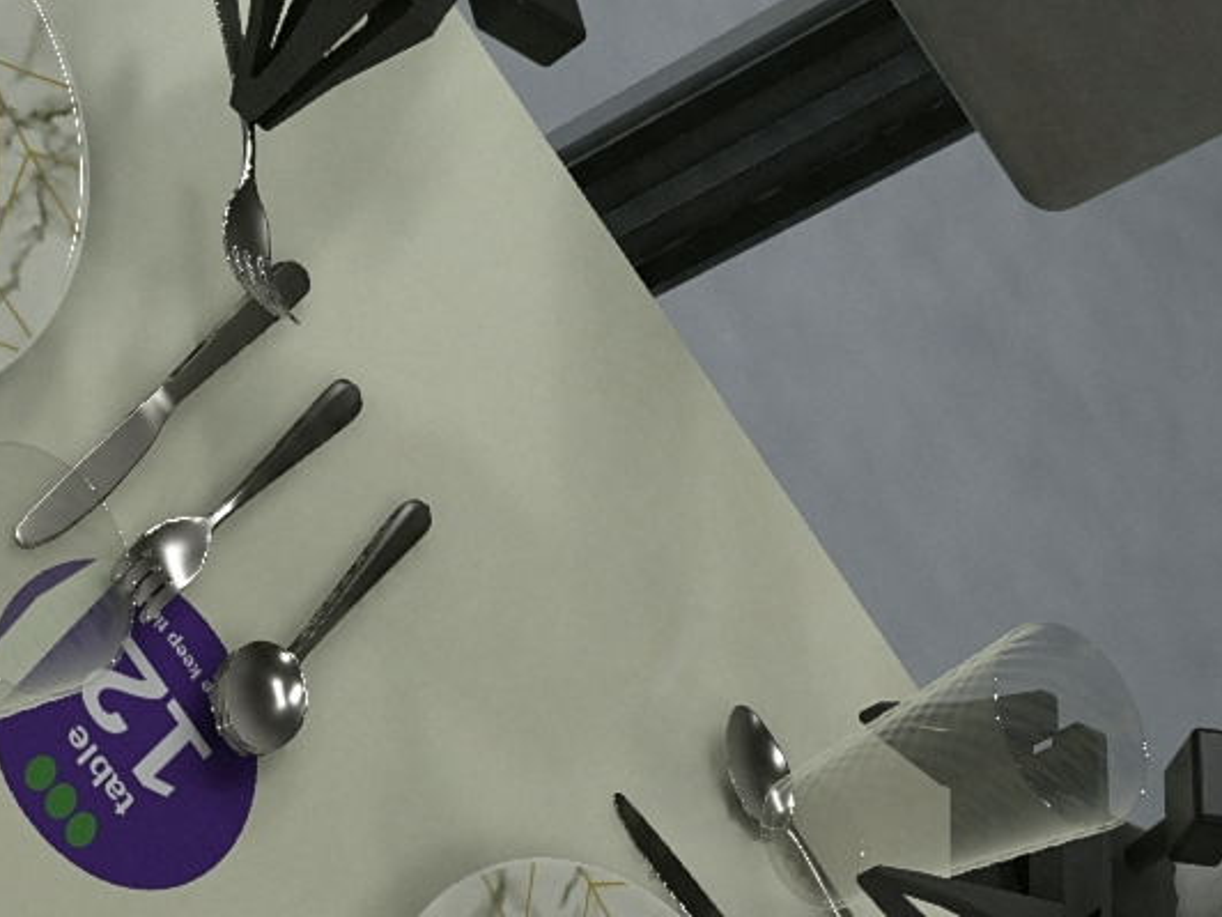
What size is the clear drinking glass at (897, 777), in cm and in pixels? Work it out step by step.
Real size ≈ 16.0 cm
Edge pixels: (762, 818), (1136, 705)
Size in the image = √((1136 - 762)² + (818 - 705)²) = 391 px
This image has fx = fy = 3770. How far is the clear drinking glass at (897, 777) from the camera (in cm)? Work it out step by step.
Depth = focal length × real size / size in the image = 3770 × 16.0 / 391 = 154.3 cm
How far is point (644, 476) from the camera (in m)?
1.649
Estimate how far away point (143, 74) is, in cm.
151.9
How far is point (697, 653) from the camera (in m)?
1.628
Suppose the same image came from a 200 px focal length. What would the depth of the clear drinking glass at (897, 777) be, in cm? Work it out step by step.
Depth = focal length × real size / size in the image = 200 × 16.0 / 391 = 8.2 cm
